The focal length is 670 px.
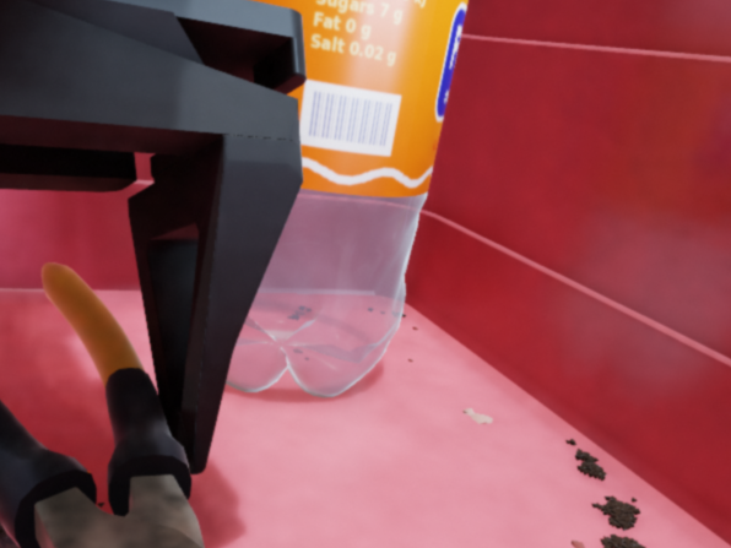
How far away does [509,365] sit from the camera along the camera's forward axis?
335mm

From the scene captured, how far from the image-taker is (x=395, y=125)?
0.804 ft

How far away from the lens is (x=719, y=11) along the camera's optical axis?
0.263 metres

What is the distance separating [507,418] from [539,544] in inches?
3.61

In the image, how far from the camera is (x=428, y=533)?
20.6 cm

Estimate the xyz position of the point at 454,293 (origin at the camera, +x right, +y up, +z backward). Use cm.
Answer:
(4.9, -1.4, -38.1)

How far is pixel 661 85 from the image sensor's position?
0.278 meters

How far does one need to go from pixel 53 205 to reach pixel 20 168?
0.617 ft

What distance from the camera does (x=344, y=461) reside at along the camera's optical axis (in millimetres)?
239

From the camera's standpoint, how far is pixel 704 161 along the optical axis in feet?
0.845

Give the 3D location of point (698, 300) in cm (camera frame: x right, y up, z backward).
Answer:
(12.1, -1.2, -25.2)

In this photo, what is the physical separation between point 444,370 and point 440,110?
13.2 centimetres

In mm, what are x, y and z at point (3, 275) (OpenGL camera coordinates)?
(-178, -2, -331)

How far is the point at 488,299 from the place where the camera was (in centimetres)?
35.5

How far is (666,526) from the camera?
236 millimetres
